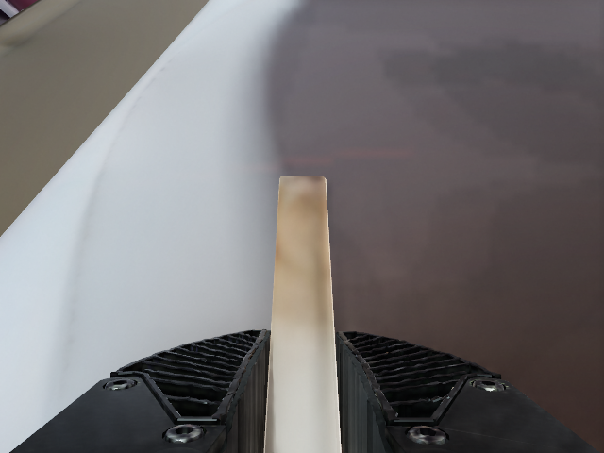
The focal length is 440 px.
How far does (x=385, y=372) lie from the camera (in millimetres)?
83

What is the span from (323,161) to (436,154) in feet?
0.227

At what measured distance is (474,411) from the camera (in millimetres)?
66

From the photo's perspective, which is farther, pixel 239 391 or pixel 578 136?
pixel 578 136

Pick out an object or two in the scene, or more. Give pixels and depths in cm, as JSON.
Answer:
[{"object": "wooden batten", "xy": [312, 333], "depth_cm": 11.9}]

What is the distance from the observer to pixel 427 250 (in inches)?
8.33

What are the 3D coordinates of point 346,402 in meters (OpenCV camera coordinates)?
(0.010, 0.040, 0.099)

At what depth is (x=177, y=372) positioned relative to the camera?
8.5cm

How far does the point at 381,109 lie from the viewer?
0.300 m

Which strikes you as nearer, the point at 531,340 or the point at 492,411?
the point at 492,411

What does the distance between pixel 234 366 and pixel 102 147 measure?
0.741 ft

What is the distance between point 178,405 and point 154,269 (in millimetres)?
144

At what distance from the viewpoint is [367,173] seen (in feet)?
0.828

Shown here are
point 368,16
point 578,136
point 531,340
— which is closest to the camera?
point 531,340

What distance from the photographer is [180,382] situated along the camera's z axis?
0.076 metres

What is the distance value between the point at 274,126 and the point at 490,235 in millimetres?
147

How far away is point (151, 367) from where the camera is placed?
88 mm

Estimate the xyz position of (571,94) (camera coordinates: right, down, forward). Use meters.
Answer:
(0.193, -0.094, 0.314)
